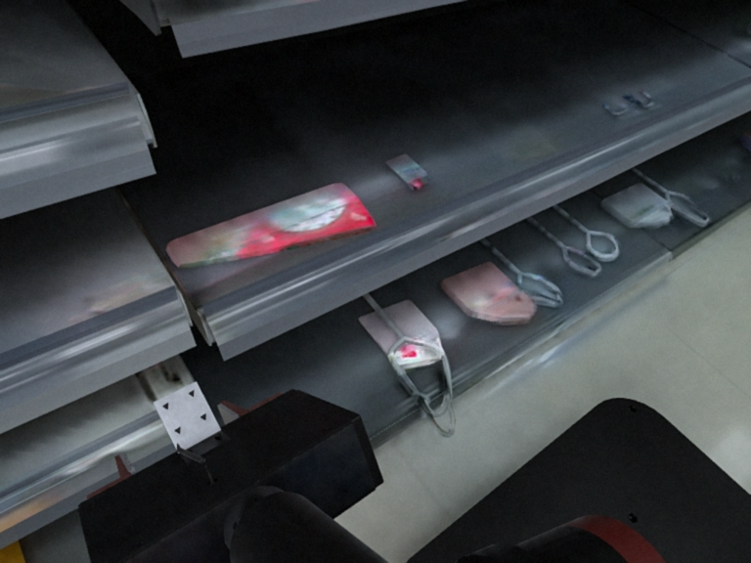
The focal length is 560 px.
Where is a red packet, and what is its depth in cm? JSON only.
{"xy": [233, 239], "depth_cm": 63.2}
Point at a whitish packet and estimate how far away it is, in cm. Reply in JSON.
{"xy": [621, 204], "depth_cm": 149.5}
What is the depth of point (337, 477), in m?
0.30
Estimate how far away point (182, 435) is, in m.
0.33
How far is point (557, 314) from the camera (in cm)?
125.0
